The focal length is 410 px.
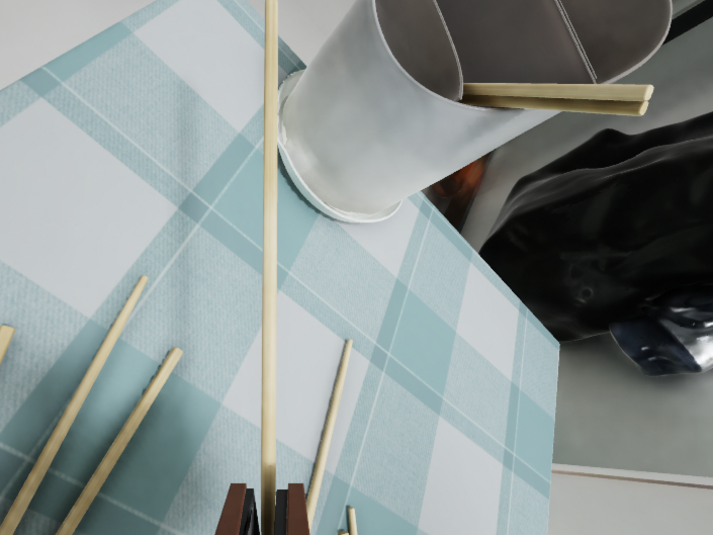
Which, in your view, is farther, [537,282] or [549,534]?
[549,534]

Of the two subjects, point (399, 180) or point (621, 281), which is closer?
point (399, 180)

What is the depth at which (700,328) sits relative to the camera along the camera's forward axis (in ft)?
1.412

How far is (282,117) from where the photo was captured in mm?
278

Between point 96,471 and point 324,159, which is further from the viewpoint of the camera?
point 324,159

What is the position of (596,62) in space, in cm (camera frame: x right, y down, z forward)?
(12.3, -10.8, 24.3)

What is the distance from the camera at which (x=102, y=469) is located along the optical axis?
0.146 m

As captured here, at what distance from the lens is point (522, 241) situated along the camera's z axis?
0.564 metres

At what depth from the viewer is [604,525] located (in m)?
0.600

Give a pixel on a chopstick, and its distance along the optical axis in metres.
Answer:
[268, 519], 0.113 metres

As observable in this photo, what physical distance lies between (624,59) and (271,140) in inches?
7.49

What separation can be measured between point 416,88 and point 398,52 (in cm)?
5.1

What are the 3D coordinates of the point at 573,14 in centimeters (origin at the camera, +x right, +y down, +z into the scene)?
(11.7, -14.0, 25.4)

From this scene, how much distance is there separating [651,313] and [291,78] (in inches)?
17.17

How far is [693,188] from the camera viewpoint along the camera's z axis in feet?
1.458

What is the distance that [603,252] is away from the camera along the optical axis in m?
0.501

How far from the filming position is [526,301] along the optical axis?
545 mm

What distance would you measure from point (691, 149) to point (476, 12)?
1.156ft
